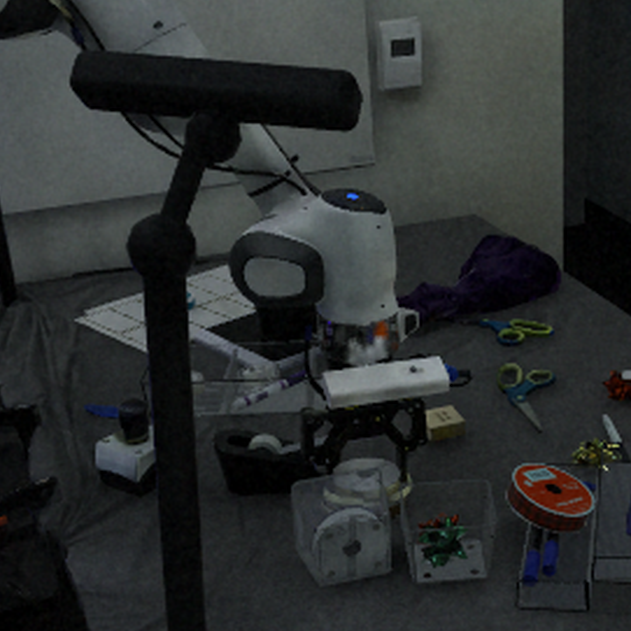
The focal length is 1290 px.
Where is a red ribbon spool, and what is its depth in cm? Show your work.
Pixel: (546, 490)
Edges: (510, 481), (588, 515)
Span in the image = sqrt((588 - 510)^2 + (515 - 481)^2) = 85 px
Actual span ≈ 9.5 cm
Distance = focal length * actual span / span in the image = 1290 * 9.5 / 85 = 144.2 cm
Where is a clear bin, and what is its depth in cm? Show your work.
Pixel: (355, 513)
Edges: (332, 475), (353, 579)
Span in the image = sqrt((353 - 332)^2 + (579 - 475)^2) = 106 px
Actual span ≈ 11.4 cm
Distance = focal length * actual span / span in the image = 1290 * 11.4 / 106 = 138.7 cm
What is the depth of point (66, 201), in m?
2.220
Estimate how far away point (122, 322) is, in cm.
206.5
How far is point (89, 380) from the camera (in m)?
1.876
